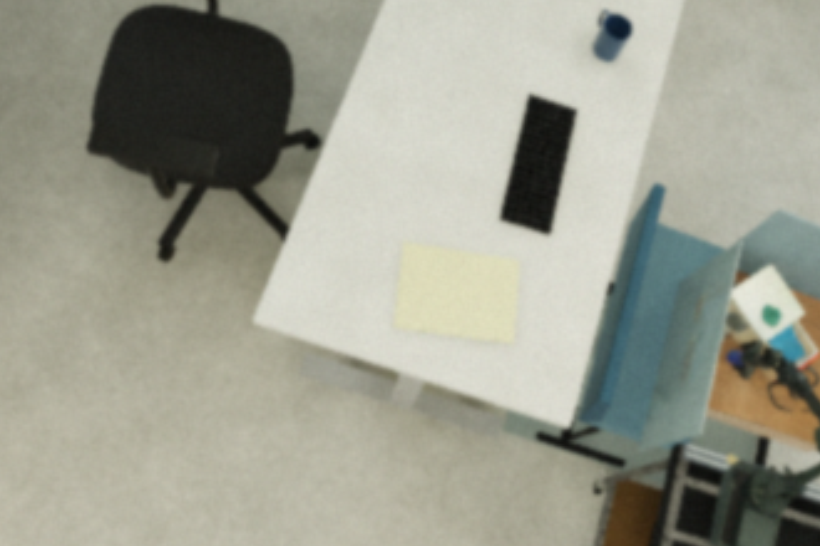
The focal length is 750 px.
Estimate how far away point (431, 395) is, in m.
2.396
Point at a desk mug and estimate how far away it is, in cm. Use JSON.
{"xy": [607, 38], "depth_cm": 193.1}
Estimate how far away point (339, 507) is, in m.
2.286
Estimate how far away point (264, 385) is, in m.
2.314
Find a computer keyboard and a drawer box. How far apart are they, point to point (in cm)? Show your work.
Computer keyboard: at (525, 194), depth: about 185.0 cm
Drawer box: at (779, 294), depth: about 190.5 cm
Difference across the image: about 68.2 cm
Depth difference = 190.5 - 185.0 = 5.5 cm
Distance = sqrt(difference across the image^2 + depth difference^2) = sqrt(68.2^2 + 5.5^2) = 68.4 cm
